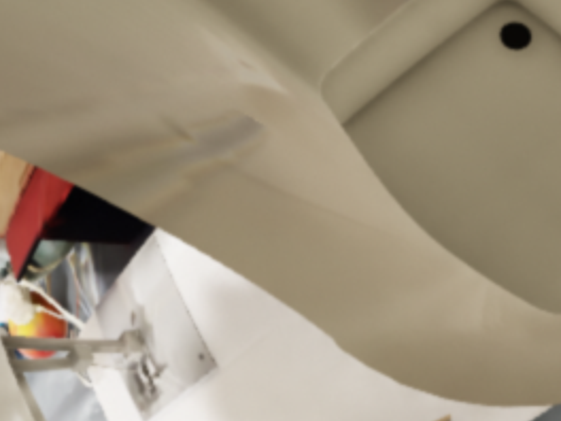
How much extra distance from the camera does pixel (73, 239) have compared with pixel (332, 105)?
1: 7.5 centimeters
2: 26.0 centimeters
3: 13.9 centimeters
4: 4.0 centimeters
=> 1
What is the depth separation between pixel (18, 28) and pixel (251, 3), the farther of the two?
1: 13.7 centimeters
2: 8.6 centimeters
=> 2
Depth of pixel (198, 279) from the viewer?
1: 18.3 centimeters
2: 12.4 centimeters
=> 1
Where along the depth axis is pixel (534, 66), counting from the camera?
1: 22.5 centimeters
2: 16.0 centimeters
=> 2
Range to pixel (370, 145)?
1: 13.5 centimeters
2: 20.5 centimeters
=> 2
